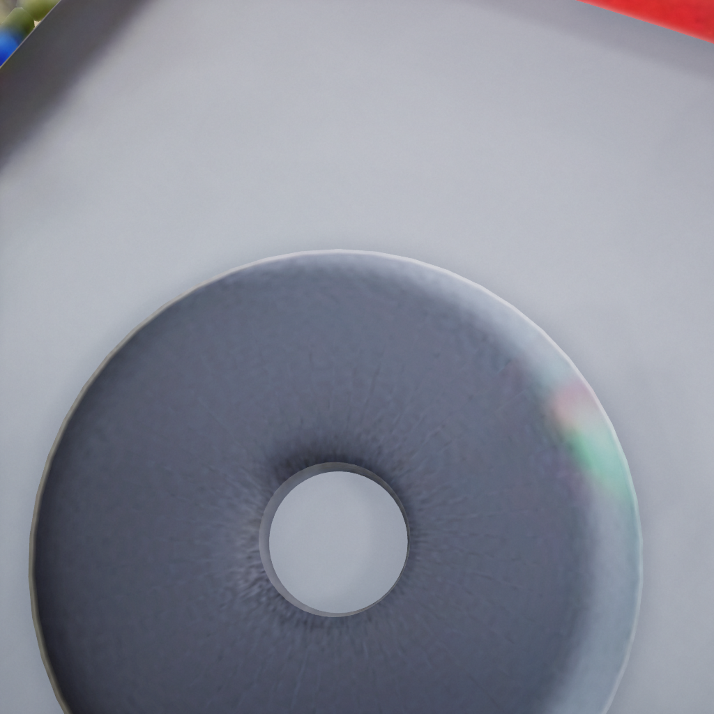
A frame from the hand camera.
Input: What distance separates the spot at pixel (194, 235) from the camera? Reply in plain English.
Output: Its depth is about 11.0 cm.
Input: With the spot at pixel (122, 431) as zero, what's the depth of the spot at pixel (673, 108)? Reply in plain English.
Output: The spot at pixel (673, 108) is 2.3 cm farther back.
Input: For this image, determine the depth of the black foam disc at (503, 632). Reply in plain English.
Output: The depth is 8.4 cm.
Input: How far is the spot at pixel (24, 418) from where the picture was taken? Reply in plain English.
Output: 10.4 cm or so.
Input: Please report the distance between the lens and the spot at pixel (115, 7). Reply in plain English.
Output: The camera is 11.8 cm from the spot at pixel (115, 7).
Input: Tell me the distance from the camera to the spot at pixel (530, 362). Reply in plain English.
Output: Approximately 9.1 cm.
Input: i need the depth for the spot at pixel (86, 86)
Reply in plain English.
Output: 11.5 cm, roughly.
